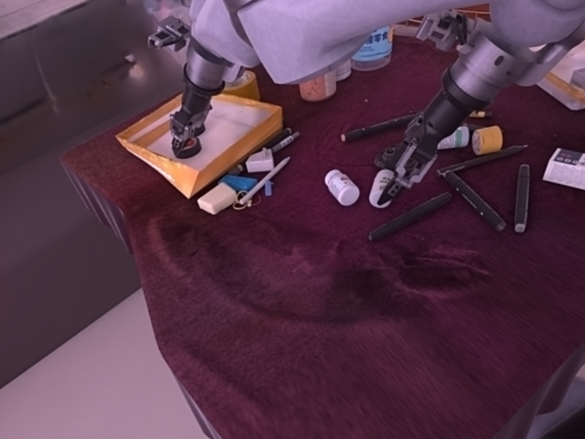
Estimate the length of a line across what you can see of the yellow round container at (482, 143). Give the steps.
True size ≈ 3.9 cm
Edges: (482, 129), (482, 154)
Apparent size = 154 − 129 = 25 px
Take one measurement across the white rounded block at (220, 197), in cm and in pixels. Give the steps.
True size ≈ 6.4 cm
Edges: (203, 209), (233, 189)
Apparent size = √((233 − 203)² + (209 − 189)²) = 36 px
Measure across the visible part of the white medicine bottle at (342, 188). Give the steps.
True size ≈ 5.8 cm
Edges: (331, 177), (355, 201)
Apparent size = √((355 − 331)² + (201 − 177)²) = 34 px
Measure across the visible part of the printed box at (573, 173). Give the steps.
True size ≈ 4.8 cm
Edges: (571, 186), (579, 152)
Apparent size = √((579 − 571)² + (186 − 152)²) = 35 px
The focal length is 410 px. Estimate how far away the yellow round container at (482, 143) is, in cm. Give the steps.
Depth = focal length × true size ÷ apparent size = 410 × 3.9 ÷ 25 = 64.0 cm
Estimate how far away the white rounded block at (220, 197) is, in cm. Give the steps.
Depth = focal length × true size ÷ apparent size = 410 × 6.4 ÷ 36 = 72.9 cm
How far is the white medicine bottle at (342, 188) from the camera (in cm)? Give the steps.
Depth = focal length × true size ÷ apparent size = 410 × 5.8 ÷ 34 = 69.9 cm
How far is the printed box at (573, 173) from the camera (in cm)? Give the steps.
Depth = focal length × true size ÷ apparent size = 410 × 4.8 ÷ 35 = 56.2 cm
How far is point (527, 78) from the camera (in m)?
0.459
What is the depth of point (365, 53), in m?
0.943
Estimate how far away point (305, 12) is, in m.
0.257
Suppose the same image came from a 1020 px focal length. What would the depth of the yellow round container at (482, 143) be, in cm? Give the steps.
Depth = focal length × true size ÷ apparent size = 1020 × 3.9 ÷ 25 = 159.1 cm
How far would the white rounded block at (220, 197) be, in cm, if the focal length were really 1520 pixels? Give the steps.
Depth = focal length × true size ÷ apparent size = 1520 × 6.4 ÷ 36 = 270.2 cm
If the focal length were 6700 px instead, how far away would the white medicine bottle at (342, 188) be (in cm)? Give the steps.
Depth = focal length × true size ÷ apparent size = 6700 × 5.8 ÷ 34 = 1142.9 cm
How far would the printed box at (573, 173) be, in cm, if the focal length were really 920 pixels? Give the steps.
Depth = focal length × true size ÷ apparent size = 920 × 4.8 ÷ 35 = 126.2 cm
